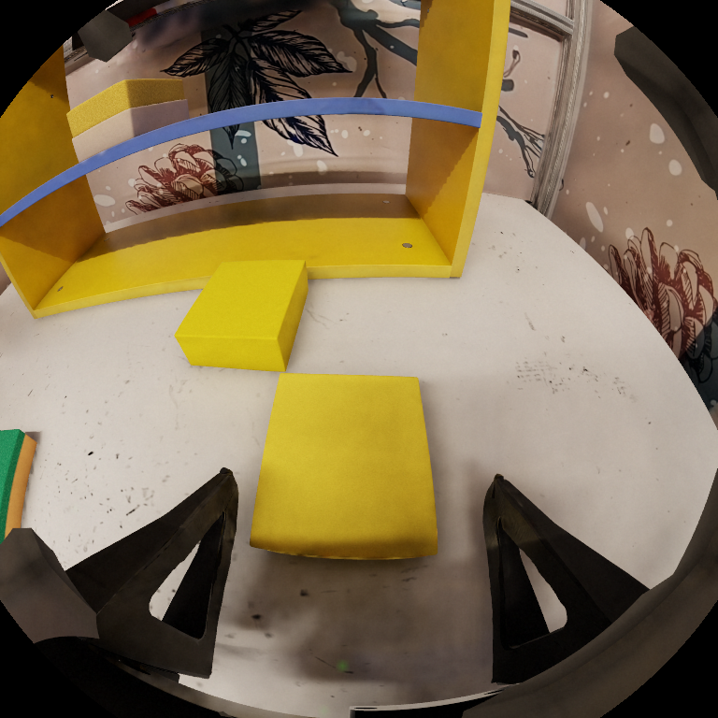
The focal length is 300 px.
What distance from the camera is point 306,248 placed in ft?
0.836

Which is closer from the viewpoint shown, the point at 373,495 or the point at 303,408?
the point at 373,495

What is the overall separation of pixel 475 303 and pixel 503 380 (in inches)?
3.14

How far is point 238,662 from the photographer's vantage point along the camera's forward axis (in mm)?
73

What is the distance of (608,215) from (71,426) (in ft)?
2.349

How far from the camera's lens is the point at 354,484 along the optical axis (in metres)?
0.110

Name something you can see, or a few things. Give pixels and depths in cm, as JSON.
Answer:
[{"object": "yellow cleaning sponge", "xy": [320, 506], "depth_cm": 10.4}]

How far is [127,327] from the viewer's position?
0.670 ft

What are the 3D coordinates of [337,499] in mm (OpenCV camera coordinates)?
(-8, 54, 106)

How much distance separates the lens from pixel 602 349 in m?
0.203

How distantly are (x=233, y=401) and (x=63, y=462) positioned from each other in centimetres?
14.0

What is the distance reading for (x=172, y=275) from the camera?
0.231m

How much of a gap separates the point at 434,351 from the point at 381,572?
0.137 metres

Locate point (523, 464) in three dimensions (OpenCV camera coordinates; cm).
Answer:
(9.1, 5.8, 14.0)

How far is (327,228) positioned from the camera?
0.930 feet

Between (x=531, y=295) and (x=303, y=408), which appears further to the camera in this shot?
(x=531, y=295)

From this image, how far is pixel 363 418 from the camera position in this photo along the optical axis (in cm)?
13.1

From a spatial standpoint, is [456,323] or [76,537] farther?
[456,323]
